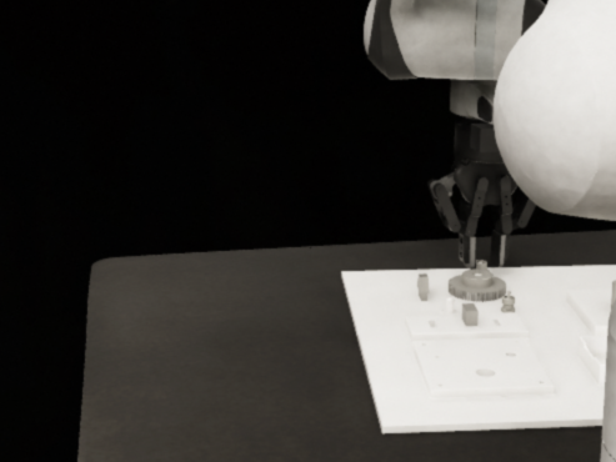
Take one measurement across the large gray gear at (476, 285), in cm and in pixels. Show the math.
Actual size ≈ 6.2 cm
Opposite edges: (448, 285), (506, 285)
Size in the image = 506 − 448 = 58 px
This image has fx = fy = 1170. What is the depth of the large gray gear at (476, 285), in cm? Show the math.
Distance = focal length × actual size / size in the image = 1170 × 6.2 / 58 = 125.1 cm
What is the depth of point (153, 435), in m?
0.962
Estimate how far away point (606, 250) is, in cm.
143.8
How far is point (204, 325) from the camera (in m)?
1.196
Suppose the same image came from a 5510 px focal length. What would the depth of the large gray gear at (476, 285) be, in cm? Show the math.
Distance = focal length × actual size / size in the image = 5510 × 6.2 / 58 = 589.0 cm
